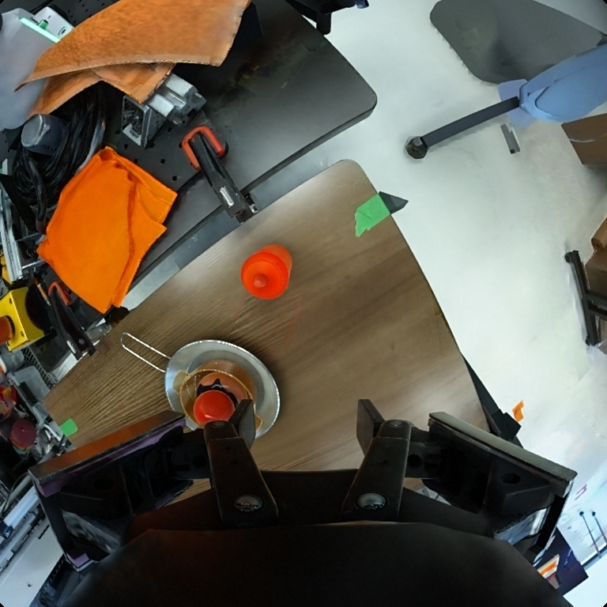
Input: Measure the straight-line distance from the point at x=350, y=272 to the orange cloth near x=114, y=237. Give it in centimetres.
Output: Approx. 25.1 centimetres
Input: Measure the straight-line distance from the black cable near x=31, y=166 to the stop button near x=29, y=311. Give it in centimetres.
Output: Approx. 19.4 centimetres
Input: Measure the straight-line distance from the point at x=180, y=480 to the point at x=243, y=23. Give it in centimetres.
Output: Approx. 36.5 centimetres
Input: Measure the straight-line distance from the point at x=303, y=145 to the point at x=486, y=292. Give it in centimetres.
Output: Approx. 103.2 centimetres
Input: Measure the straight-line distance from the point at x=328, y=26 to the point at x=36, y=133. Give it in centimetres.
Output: Approx. 40.0 centimetres
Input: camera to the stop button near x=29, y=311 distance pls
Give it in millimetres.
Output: Approx. 280 millimetres
